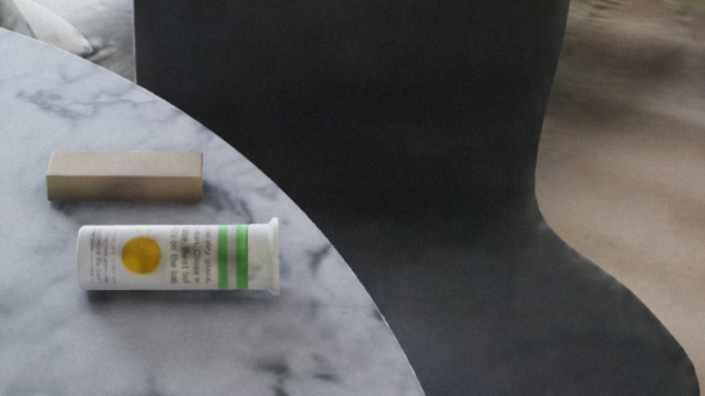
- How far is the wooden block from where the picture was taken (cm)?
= 55.1
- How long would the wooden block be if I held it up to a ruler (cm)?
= 7.6
